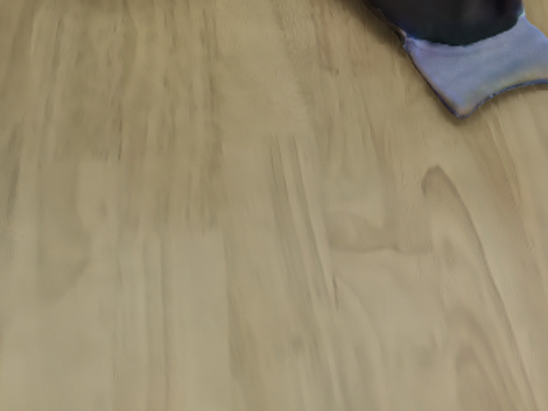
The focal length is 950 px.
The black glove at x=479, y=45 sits 522 millimeters from the camera.
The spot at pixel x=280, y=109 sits 505 millimeters from the camera.
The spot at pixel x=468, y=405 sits 431 millimeters from the camera.
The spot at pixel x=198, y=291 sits 449 millimeters from the camera.
